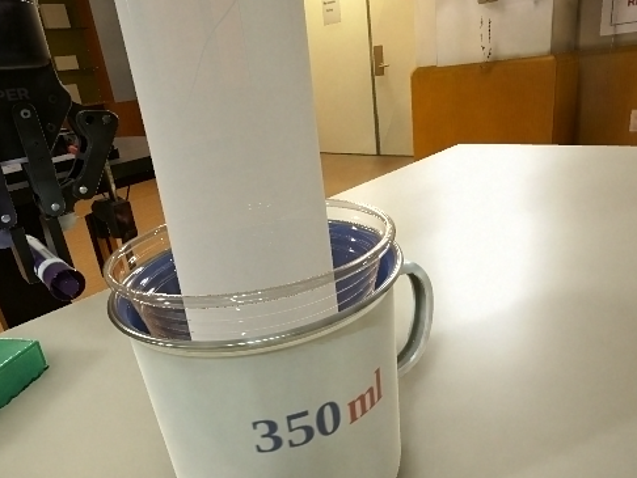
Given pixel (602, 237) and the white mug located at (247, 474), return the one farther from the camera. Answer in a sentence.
Pixel (602, 237) is the farther one.
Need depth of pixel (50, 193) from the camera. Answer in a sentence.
It's about 28.5cm away.
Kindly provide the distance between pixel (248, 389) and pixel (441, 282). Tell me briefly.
Somewhere around 22.6cm.
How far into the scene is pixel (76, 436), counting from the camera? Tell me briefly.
About 21.8cm.
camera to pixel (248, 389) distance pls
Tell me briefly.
Depth: 12.2cm.
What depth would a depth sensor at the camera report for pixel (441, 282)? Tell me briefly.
32.3cm, roughly.
